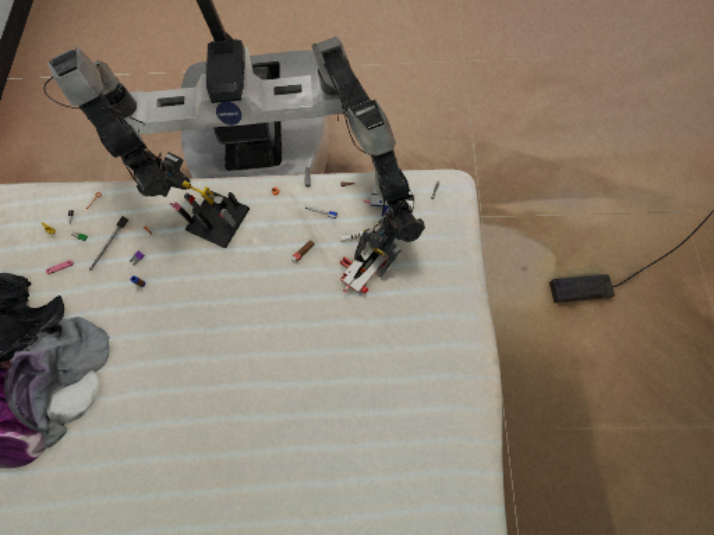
In the actual world, the black square stand seen at (221, 226) is how far from the point at (247, 262), in centimeters? Just the number. 14
For this image, determine the depth of the black square stand seen at (221, 226). Measure in centimeters. Just the number. 127
The point at (34, 272) is how far from the camera, in centimeters? Just the number. 126
In this picture, how far from the camera is the point at (232, 199), in centimeters? Just the number. 125
please estimate depth for the point at (56, 138)
Measure in centimeters. Just the number. 194
From this vantage point, how far off is the point at (119, 215), in centimeters? Just the number. 132
How do the point at (247, 262) and the point at (633, 141) compare, which is closer to the camera? point at (247, 262)
is the point at (677, 300) further away than 70 cm from cam
(Y/N) Y.
